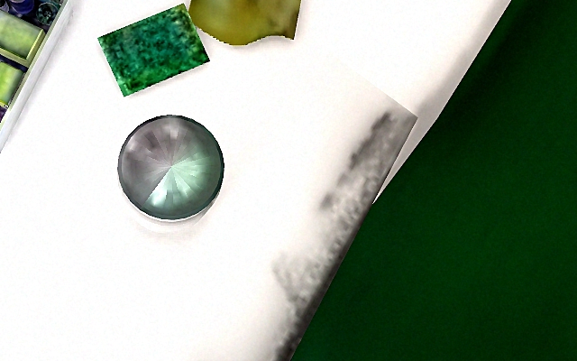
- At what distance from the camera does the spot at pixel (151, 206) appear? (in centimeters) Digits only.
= 45
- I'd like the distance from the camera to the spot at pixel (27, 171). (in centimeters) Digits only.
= 55
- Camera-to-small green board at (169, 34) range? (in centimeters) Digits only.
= 57
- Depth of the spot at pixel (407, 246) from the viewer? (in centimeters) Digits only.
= 59
